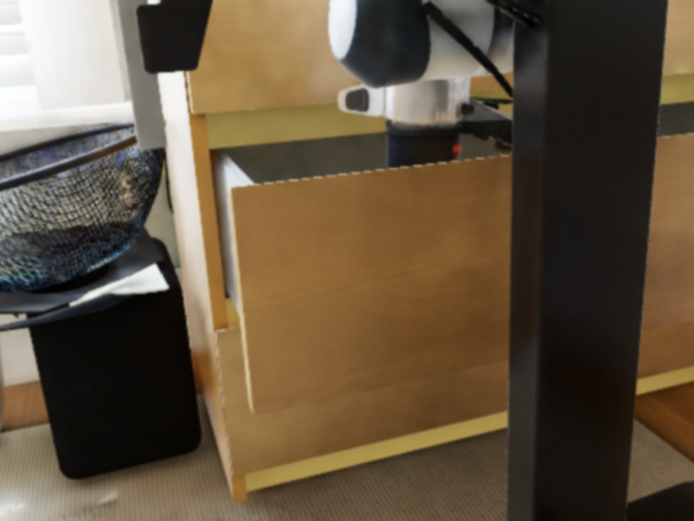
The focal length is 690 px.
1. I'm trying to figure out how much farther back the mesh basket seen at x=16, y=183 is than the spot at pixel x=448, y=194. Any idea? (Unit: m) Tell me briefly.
About 0.131 m further away.
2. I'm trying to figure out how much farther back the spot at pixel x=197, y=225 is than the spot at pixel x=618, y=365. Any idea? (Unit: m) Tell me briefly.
About 0.272 m further away.
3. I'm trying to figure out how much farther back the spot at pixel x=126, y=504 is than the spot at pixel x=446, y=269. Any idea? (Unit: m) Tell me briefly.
About 0.297 m further away.
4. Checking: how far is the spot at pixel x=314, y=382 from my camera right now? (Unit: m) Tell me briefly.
Close to 0.621 m.
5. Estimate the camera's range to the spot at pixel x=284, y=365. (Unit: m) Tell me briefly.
0.605 m, roughly.
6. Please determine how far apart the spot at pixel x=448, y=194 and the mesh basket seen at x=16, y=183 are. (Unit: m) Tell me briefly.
0.459 m
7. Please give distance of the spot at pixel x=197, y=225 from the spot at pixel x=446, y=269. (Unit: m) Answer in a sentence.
The distance is about 0.341 m.
